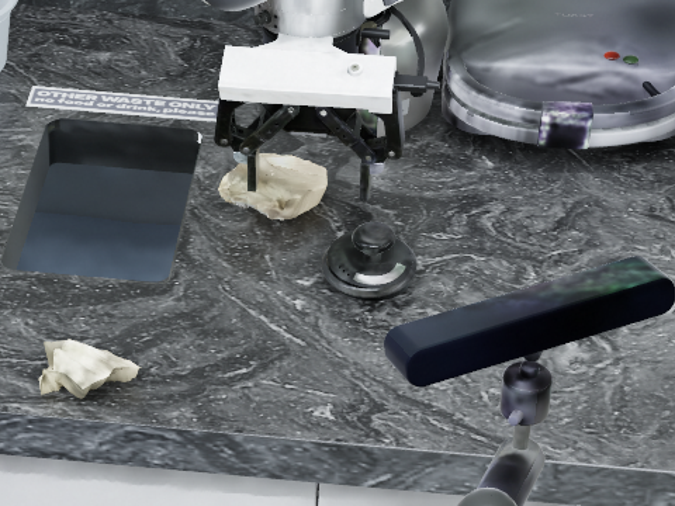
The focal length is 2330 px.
The photo places the black kettle lid seen at (362, 259) at a depth of 6 ft.
The camera is separated from the spot at pixel (639, 177) by 7 ft.
Looking through the camera, the beige crumpled paper seen at (305, 179) is about 7 ft away.
The Euclidean distance from the beige crumpled paper seen at (305, 179) to the spot at pixel (104, 69) measures 1 ft.
Between the spot at pixel (311, 35) and the spot at pixel (104, 69), the one closer to the camera is the spot at pixel (311, 35).
Measured from the camera, the spot at pixel (466, 489) is 6 ft away.
The spot at pixel (460, 264) sits 7 ft from the camera.
